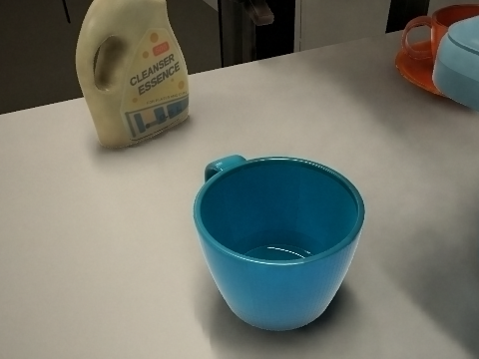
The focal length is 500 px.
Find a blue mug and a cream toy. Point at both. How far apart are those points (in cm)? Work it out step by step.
Blue mug: pixel (281, 241), depth ≈ 21.2 cm
Cream toy: pixel (154, 95), depth ≈ 27.5 cm
Difference in the image plane ≈ 10.0 cm
Depth difference = 27.5 - 21.2 = 6.3 cm
Straight-line distance = sqrt(difference in the image plane^2 + depth difference^2) = sqrt(10.0^2 + 6.3^2) = 11.8 cm
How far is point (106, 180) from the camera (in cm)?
25.5
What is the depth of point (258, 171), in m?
0.197
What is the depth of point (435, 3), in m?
1.198
